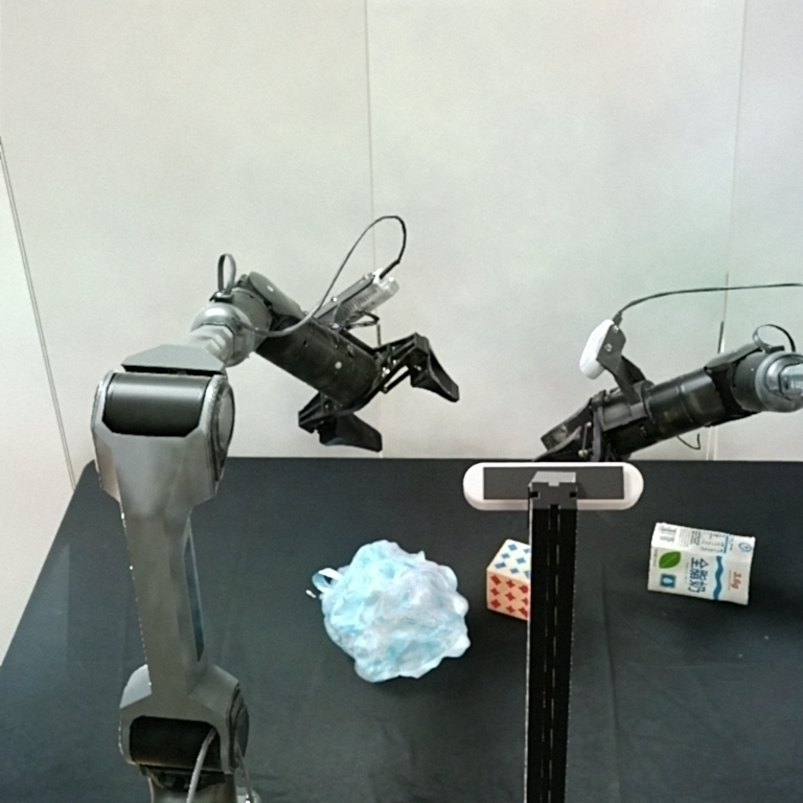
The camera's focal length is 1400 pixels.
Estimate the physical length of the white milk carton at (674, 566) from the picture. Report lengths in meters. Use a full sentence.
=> The span of the white milk carton at (674, 566) along its longest direction is 0.10 m.
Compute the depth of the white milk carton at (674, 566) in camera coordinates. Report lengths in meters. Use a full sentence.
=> From the lens, the white milk carton at (674, 566) is about 1.53 m away.
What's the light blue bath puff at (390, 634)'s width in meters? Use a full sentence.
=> The real width of the light blue bath puff at (390, 634) is about 0.14 m.
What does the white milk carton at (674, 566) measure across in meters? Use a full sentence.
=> From the image, the width of the white milk carton at (674, 566) is estimated at 0.07 m.
